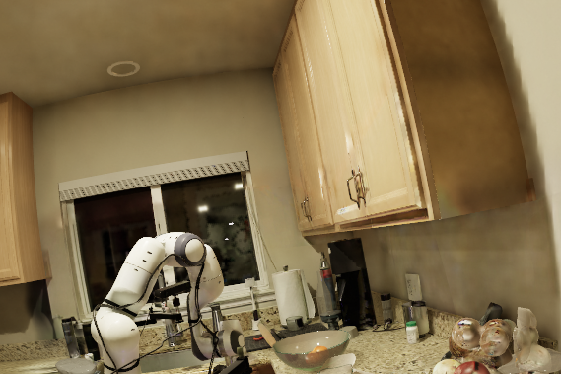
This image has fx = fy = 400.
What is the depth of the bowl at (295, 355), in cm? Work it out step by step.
Actual size ≈ 24.3 cm
Edge pixels: (278, 357), (348, 345)
Size in the image = √((348 − 278)² + (357 − 345)²) = 71 px
Depth = focal length × actual size ÷ size in the image = 400 × 24.3 ÷ 71 = 136.9 cm
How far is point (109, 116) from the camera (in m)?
2.151
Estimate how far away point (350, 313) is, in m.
1.812
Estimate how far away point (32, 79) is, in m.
1.722
